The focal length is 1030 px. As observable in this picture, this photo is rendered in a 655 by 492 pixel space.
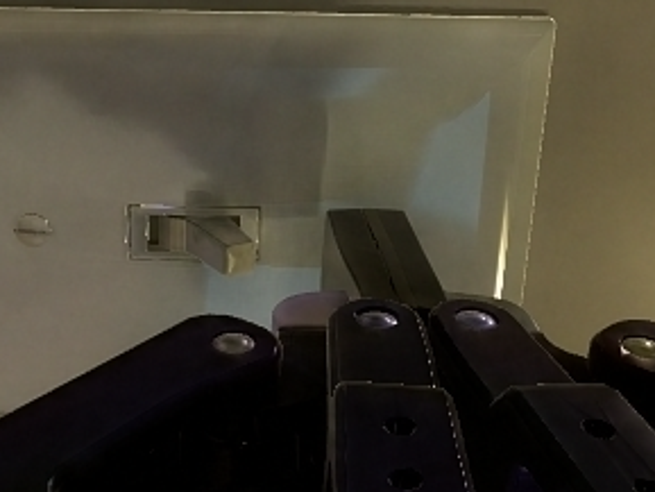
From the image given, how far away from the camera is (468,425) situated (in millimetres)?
117

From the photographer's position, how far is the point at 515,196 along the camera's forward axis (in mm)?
193

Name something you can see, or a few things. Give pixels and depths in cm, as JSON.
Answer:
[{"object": "light switch toggle", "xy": [180, 234], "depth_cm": 18.8}]

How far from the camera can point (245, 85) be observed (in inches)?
7.00

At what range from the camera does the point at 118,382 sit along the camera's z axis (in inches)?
4.30

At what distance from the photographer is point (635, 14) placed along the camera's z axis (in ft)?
0.616

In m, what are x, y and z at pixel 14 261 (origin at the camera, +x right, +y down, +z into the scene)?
(-0.059, 0.003, 0.189)

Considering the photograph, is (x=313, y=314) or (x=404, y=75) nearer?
(x=313, y=314)

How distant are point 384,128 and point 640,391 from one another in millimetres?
77

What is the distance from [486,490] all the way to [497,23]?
95mm

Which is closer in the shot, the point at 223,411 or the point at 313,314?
the point at 223,411

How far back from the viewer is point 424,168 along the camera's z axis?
0.189 meters

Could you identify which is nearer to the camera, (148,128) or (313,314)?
(313,314)

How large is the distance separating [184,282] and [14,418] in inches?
3.63

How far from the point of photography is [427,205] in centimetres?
19.2

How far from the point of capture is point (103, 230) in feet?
0.616

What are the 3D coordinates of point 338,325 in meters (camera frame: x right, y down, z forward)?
(0.001, 0.009, 0.125)

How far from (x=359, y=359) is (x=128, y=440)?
29mm
